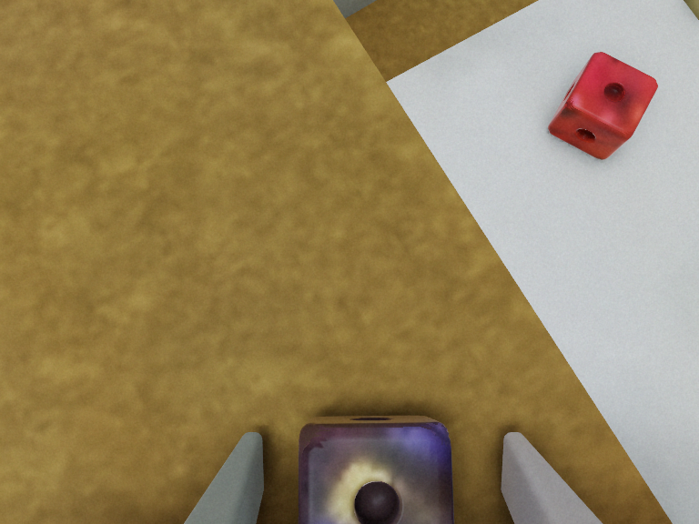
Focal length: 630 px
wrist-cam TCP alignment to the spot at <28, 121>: 108 mm to the left, then 91 mm up
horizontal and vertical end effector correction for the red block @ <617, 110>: 113 mm to the right, then 97 mm up
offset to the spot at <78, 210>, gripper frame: 91 mm to the left, then 64 mm up, then 33 mm forward
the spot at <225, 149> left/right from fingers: 47 mm to the left
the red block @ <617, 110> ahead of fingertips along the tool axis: 140 mm
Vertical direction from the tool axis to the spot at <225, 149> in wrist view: up
